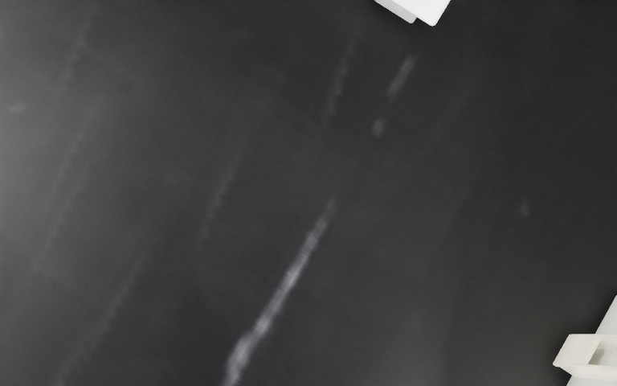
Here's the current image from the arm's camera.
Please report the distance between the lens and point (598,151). ~288 millimeters
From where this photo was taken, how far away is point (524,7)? ~300 millimeters
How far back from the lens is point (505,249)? ~278 millimeters
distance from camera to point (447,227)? ~279 millimeters
